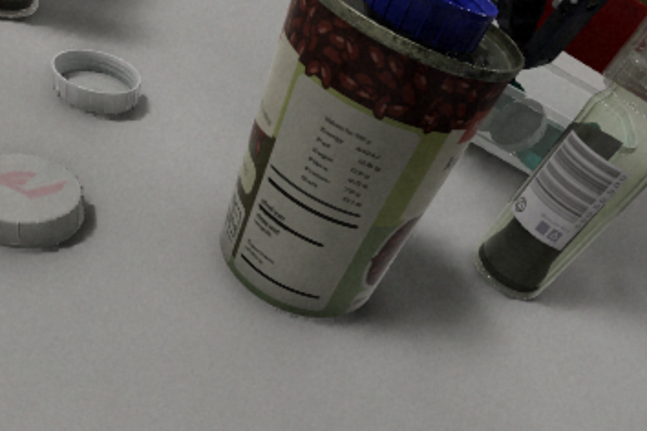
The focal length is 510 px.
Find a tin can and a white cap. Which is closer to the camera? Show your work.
Tin can: at (307, 174), depth ≈ 16.1 cm
White cap: at (30, 187), depth ≈ 18.3 cm
Depths: 16.1 < 18.3
Answer: tin can
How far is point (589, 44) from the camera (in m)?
1.383
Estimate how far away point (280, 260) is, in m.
0.185
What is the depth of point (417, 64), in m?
0.132
